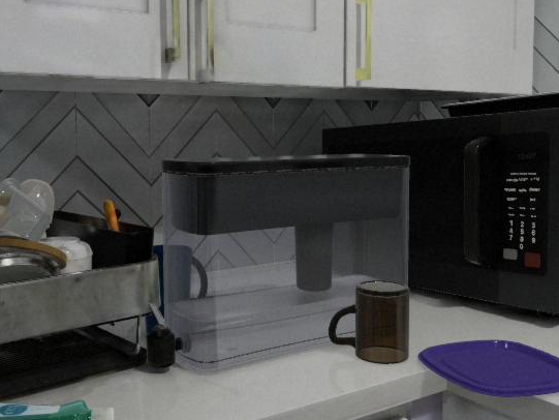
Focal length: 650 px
> From this vantage point, how far off is the brown mug @ (x=376, y=340) (centimeters)? Answer in JSON.
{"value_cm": 84.5}
> Compare the depth of the purple lid @ (x=457, y=360) and the surface at (x=171, y=401); which is closer to the camera? Answer in JSON.
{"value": "surface at (x=171, y=401)"}
> Guess how far the large clear container @ (x=303, y=257) is from the lens. Use centimeters. Answer in JSON.
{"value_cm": 87.0}
> Give the depth of the dish rack @ (x=103, y=290) relative to the camera. Use centimeters. Answer in JSON.
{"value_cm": 77.1}
